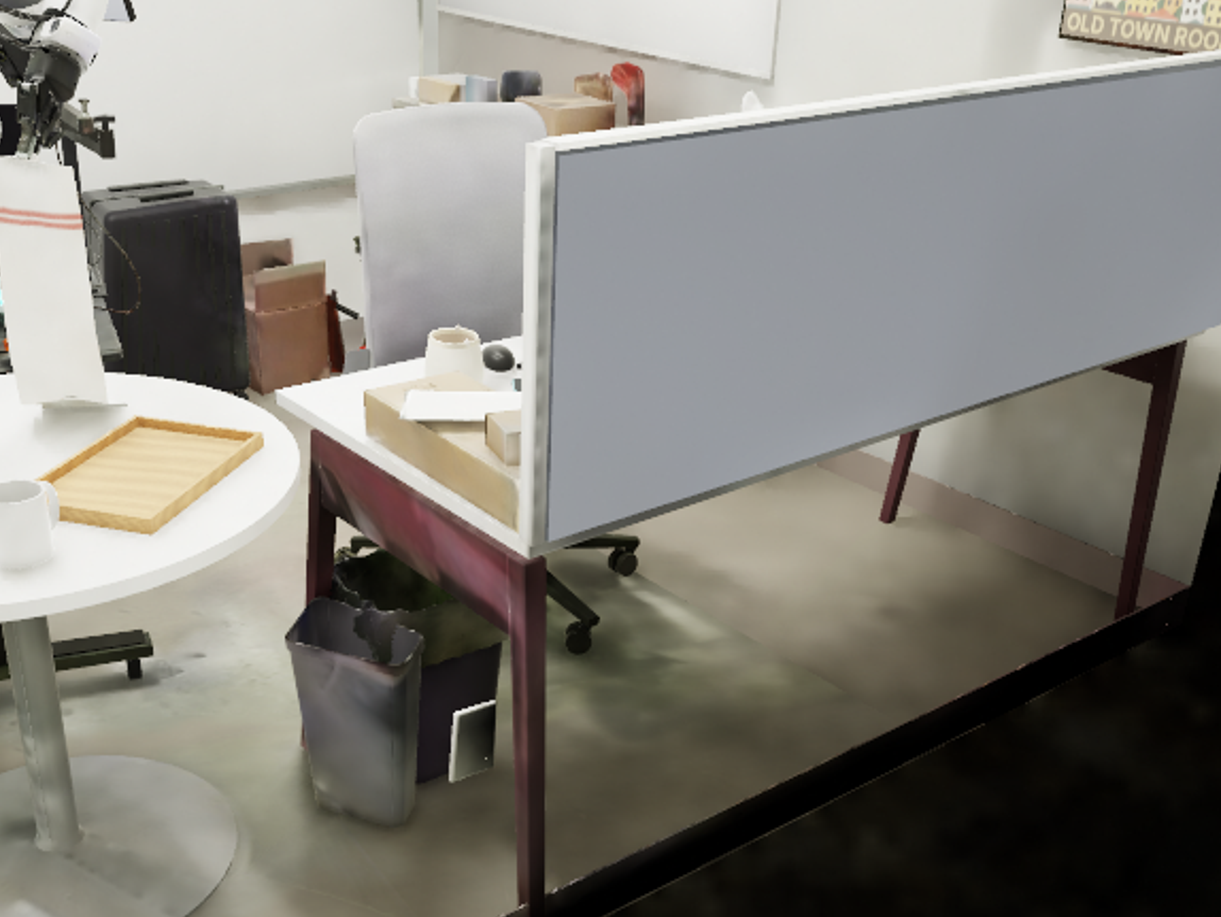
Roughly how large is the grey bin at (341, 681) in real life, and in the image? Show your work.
Physical size: about 38.9 cm
Edges: (345, 814), (355, 608)
Apparent size = sqrt((355 - 345)^2 + (814 - 608)^2) = 206 px
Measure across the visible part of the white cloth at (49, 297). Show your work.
Physical size: about 39.6 cm
Edges: (18, 157), (73, 405)
Apparent size = sqrt((73 - 18)^2 + (405 - 157)^2) = 254 px
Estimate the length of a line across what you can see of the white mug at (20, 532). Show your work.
Physical size: about 12.5 cm
Edges: (20, 479), (20, 568)
Apparent size = 568 - 479 = 89 px
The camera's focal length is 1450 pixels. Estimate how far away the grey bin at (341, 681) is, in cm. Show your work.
Distance = focal length * physical size / apparent size = 1450 * 38.9 / 206 = 273.8 cm
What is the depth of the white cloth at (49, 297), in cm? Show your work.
Distance = focal length * physical size / apparent size = 1450 * 39.6 / 254 = 226.1 cm
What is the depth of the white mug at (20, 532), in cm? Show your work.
Distance = focal length * physical size / apparent size = 1450 * 12.5 / 89 = 203.7 cm
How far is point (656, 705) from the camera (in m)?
3.060
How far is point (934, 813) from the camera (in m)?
2.742
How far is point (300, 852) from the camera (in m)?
2.593
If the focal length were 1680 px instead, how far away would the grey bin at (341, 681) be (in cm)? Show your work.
Distance = focal length * physical size / apparent size = 1680 * 38.9 / 206 = 317.2 cm
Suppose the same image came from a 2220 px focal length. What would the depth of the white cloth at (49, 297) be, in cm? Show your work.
Distance = focal length * physical size / apparent size = 2220 * 39.6 / 254 = 346.1 cm
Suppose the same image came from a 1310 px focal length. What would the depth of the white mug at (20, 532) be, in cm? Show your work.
Distance = focal length * physical size / apparent size = 1310 * 12.5 / 89 = 184.0 cm
